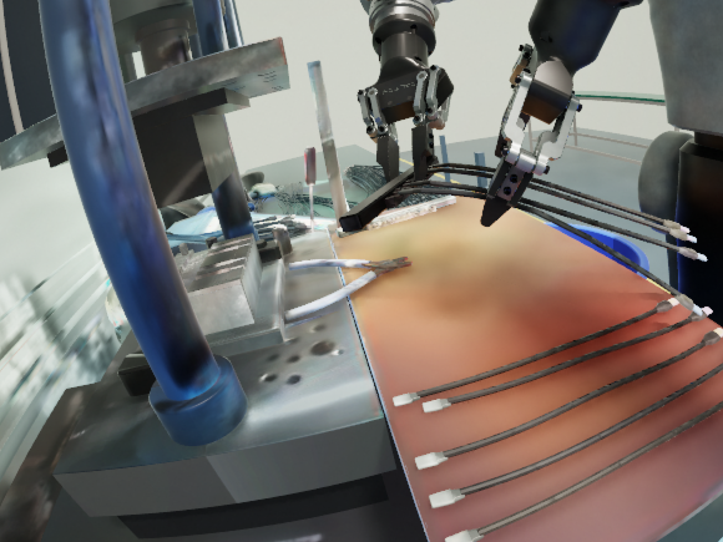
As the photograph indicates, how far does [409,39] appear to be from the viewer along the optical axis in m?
0.364

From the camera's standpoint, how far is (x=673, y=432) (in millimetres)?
165

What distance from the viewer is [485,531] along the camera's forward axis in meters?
0.153

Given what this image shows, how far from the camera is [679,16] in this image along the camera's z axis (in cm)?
25.6

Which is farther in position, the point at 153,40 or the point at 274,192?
the point at 274,192

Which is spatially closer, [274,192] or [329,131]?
[329,131]

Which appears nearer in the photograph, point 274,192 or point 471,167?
point 471,167

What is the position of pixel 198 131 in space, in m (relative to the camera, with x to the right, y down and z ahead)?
(-0.135, -0.115, 0.310)

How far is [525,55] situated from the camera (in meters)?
0.244

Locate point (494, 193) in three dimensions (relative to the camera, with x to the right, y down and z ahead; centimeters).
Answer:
(8.2, -4.8, 24.4)

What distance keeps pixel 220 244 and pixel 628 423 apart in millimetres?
442

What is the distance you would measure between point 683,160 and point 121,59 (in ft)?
2.111

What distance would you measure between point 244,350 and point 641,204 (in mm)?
493

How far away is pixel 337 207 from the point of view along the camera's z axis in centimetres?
59.3

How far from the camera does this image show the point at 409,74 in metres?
0.360

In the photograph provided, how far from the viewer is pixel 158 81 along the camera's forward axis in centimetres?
23.1

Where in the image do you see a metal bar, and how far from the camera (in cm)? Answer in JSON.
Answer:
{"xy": [340, 197], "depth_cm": 58.7}

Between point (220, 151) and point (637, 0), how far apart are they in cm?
37.2

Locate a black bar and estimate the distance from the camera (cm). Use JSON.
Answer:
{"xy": [388, 197], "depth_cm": 29.5}
